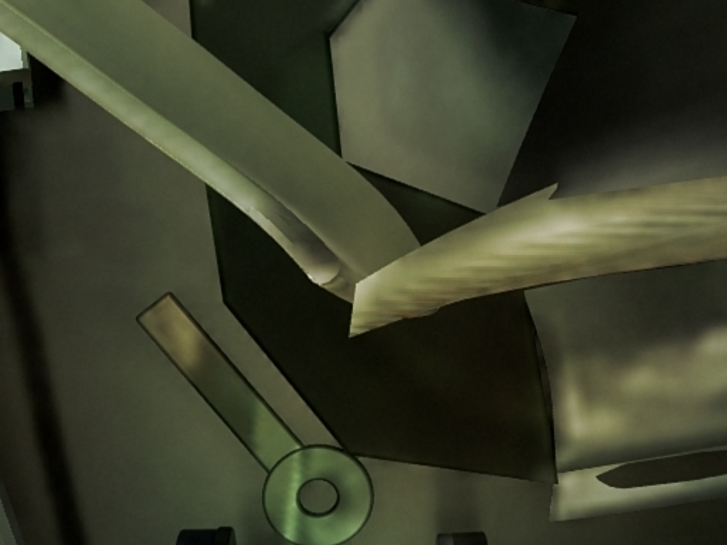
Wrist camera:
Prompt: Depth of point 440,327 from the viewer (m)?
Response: ~0.166m

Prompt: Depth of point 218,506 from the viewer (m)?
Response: ~0.171m

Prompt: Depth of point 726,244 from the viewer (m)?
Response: ~0.074m

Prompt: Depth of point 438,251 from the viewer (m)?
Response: ~0.065m

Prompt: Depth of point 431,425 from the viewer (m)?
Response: ~0.167m

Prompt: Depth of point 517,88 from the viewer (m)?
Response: ~0.171m

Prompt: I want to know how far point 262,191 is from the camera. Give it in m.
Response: ~0.073m

